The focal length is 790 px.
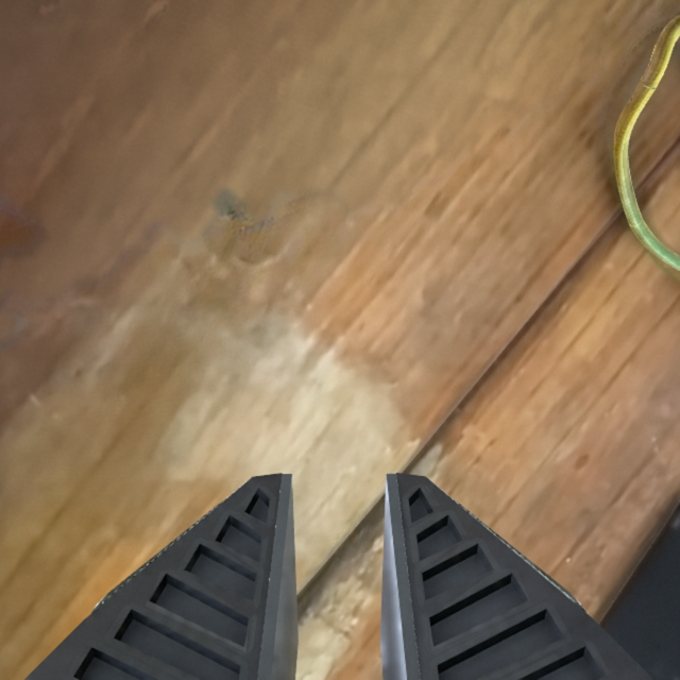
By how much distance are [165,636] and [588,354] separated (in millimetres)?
202

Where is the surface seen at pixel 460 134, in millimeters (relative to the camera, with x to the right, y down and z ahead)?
(31, -53, 204)

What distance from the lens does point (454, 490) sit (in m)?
0.25

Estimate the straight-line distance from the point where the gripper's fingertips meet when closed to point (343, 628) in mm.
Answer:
168

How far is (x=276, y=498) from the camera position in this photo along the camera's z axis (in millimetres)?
83

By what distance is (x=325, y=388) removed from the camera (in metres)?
0.21

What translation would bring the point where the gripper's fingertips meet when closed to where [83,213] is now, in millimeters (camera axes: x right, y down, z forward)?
(-57, -55, 82)

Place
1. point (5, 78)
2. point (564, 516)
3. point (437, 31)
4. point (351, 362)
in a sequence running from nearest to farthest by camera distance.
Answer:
point (5, 78) < point (437, 31) < point (351, 362) < point (564, 516)

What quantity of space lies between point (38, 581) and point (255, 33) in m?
0.14

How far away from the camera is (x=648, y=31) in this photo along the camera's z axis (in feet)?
0.71

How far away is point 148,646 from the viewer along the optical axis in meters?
0.07

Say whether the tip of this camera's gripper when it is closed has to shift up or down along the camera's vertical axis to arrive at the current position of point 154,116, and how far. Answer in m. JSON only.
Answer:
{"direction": "up", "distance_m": 0.076}

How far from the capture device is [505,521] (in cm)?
25.9

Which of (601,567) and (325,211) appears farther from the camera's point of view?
(601,567)

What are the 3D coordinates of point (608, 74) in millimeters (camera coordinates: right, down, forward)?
(73, -72, 215)

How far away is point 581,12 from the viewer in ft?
0.67

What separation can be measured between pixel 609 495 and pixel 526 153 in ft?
0.42

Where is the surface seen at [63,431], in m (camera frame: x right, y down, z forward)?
(-0.067, 0.022, 0.190)

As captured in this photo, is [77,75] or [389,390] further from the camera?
[389,390]

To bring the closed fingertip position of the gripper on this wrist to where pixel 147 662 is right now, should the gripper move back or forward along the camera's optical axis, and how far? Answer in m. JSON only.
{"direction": "back", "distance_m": 0.026}

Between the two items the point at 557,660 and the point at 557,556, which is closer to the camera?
the point at 557,660

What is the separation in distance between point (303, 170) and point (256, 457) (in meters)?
0.08

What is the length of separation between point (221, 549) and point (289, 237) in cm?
12.7

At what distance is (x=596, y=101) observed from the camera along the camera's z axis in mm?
216

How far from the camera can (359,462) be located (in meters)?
0.23

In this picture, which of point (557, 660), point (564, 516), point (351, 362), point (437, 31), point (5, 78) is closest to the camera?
point (557, 660)

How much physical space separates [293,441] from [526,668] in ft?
0.51
